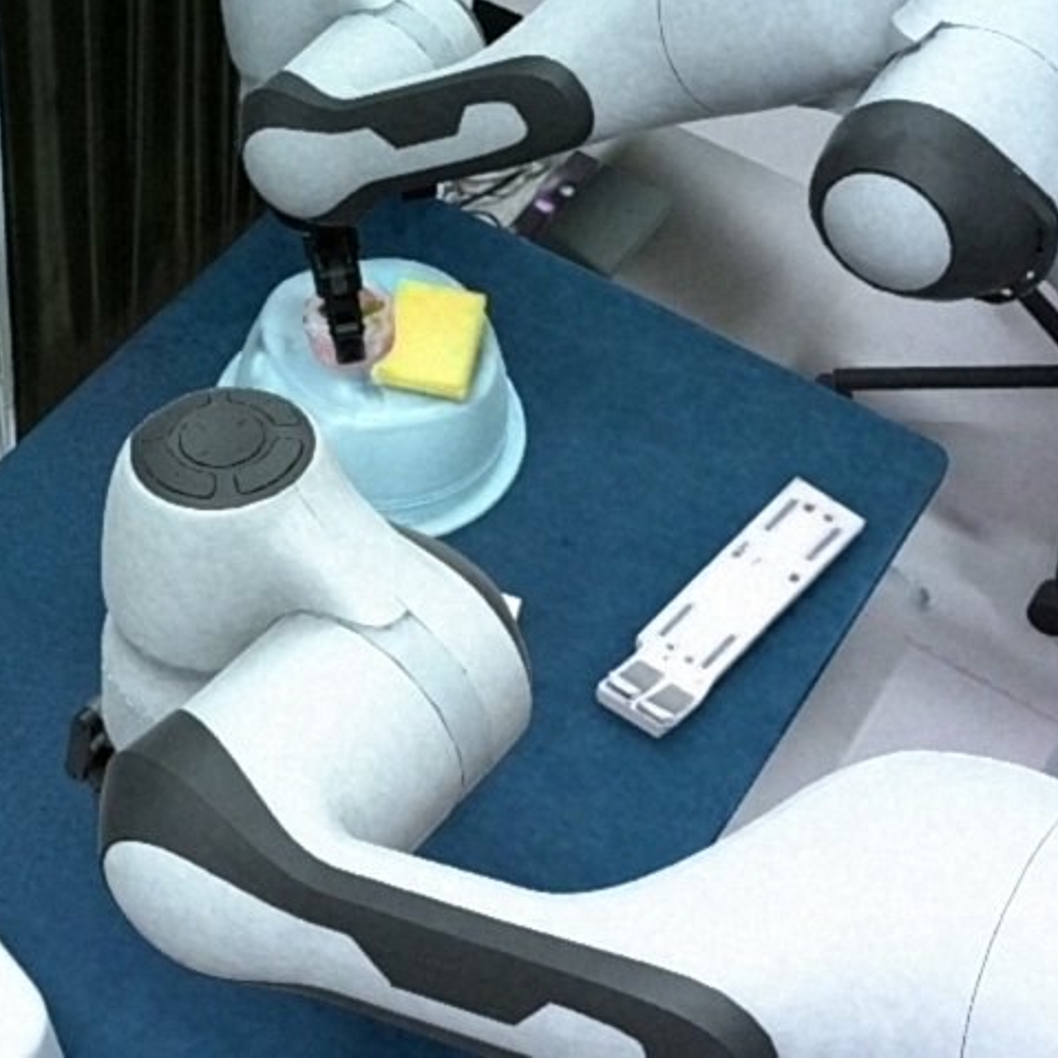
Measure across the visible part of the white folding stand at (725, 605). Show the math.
Real span ~ 6.4 cm
Edge pixels: (695, 577), (758, 635)
Span in pixels = sqrt((758 - 695)**2 + (635 - 577)**2) = 86 px
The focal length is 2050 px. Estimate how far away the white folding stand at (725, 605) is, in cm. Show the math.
Depth = focal length * real span / span in pixels = 2050 * 6.4 / 86 = 152.6 cm
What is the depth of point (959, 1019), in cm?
57.4
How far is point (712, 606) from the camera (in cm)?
151.2
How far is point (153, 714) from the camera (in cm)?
82.2
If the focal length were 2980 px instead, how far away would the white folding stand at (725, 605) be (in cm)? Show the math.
Depth = focal length * real span / span in pixels = 2980 * 6.4 / 86 = 221.8 cm
